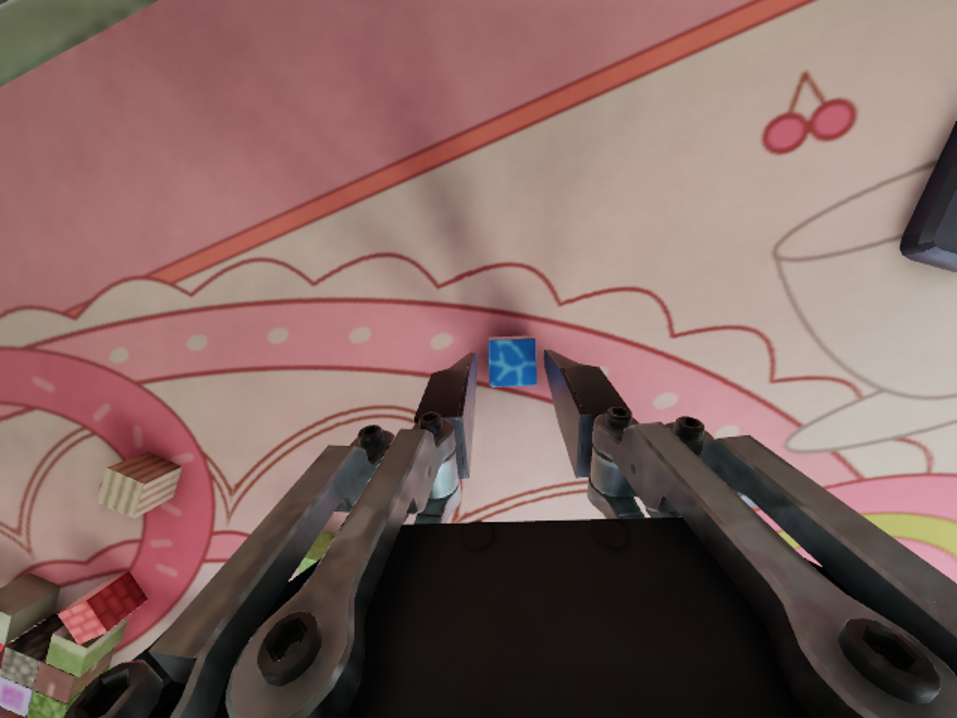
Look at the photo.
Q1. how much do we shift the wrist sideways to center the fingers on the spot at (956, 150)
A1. Centering the tool tip on the spot at (956, 150) calls for a sideways translation of 17.2 cm to the right.

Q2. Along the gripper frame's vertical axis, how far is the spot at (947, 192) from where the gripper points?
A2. Viewed through the wrist-mounted camera, the spot at (947, 192) is displaced vertically from the gripper's boresight by 6.4 cm up.

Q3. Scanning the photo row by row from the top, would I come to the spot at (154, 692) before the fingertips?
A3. No.

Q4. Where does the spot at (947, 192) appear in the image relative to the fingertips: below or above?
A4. The spot at (947, 192) appears above the fingertips in the image.

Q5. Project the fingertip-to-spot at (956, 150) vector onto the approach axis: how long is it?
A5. Only counting the approach direction, the spot at (956, 150) is forward of the fingertip plane by 2.7 cm.

